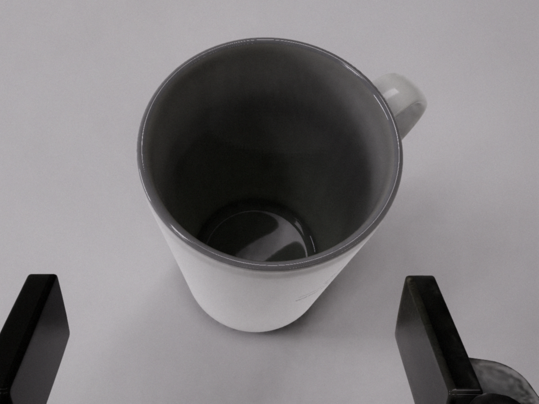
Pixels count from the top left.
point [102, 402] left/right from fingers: left 6.2 cm
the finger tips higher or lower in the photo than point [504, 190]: lower
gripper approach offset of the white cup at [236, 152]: 10.3 cm
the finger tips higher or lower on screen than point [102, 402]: higher
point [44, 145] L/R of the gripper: left
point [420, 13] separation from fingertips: 27.7 cm
